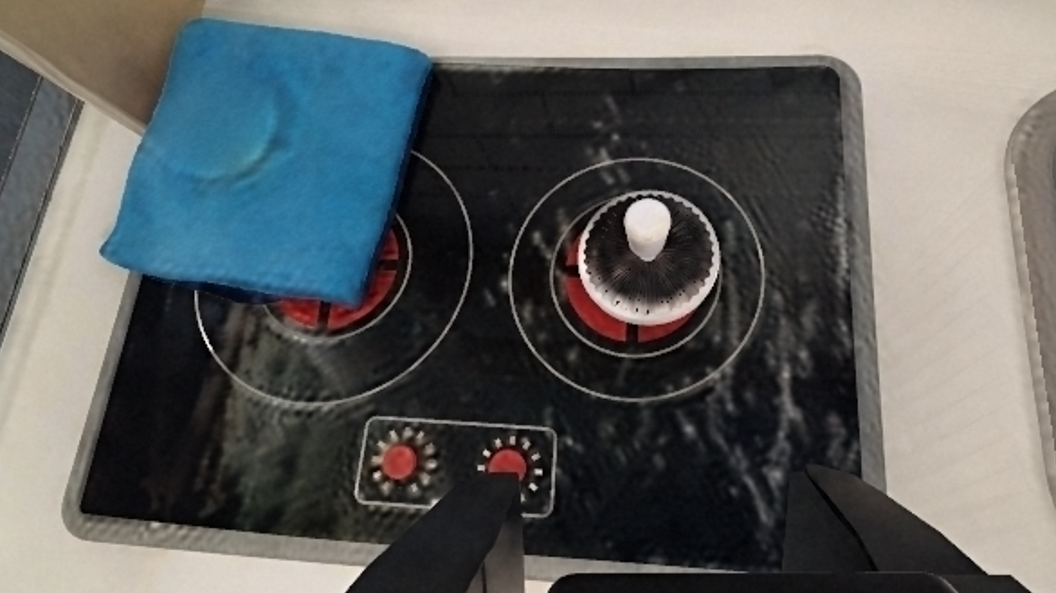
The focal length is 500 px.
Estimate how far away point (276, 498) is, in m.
0.171
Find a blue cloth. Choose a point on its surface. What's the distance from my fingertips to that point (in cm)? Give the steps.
Where the fingertips would meet: at (648, 512), depth: about 10.3 cm
Blue cloth: at (242, 127), depth: about 19.7 cm
Ahead = object depth - fingertip depth = 19.7 - 10.3 = 9.4 cm
Right of the fingertips: about -15.0 cm
Down from the fingertips: about -11.9 cm
Total distance = sqrt(ahead^2 + right^2 + down^2) = sqrt(9.4^2 + (-15.0)^2 + (-11.9)^2) = 21.3 cm
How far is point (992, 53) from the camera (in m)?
0.192
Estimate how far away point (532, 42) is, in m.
0.210
